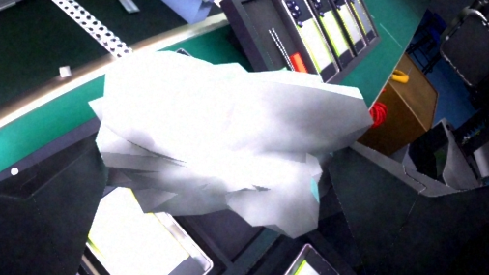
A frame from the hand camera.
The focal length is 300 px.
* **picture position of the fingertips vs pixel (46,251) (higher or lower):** higher
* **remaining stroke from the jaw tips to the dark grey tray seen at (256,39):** 31.6 cm
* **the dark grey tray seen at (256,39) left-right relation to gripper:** right
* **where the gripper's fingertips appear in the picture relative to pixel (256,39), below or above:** below
